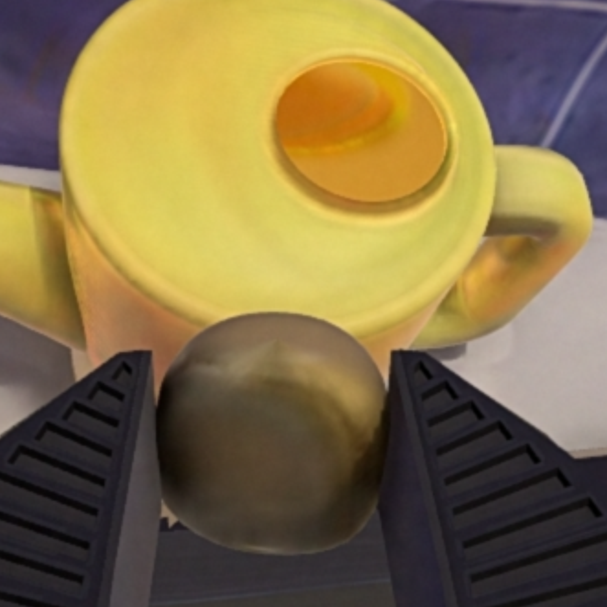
- the yellow watering can seen at (x=186, y=136) lateral offset from jaws: left: 1.7cm
- the yellow watering can seen at (x=186, y=136) above/below tool axis (wrist cam): up: 0.3cm
- end effector to the yellow watering can seen at (x=186, y=136) axial: 9.7cm
